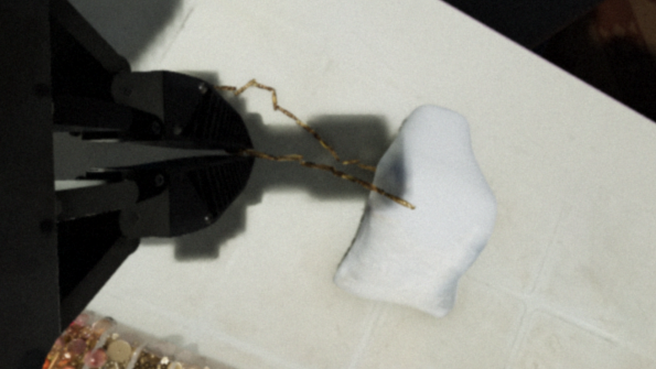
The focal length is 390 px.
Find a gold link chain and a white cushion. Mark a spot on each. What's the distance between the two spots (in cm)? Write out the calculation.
Gold link chain: pixel (354, 180), depth ≈ 17.9 cm
White cushion: pixel (396, 266), depth ≈ 19.3 cm
Gap across the image ≈ 4.8 cm
Depth gap = 19.3 - 17.9 = 1.4 cm
Straight-line distance = √(gap across the image² + depth gap²) = √(4.8² + 1.4²) = 5.0 cm
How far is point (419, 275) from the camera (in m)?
0.193
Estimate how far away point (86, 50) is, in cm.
9.7
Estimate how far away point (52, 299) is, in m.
0.071
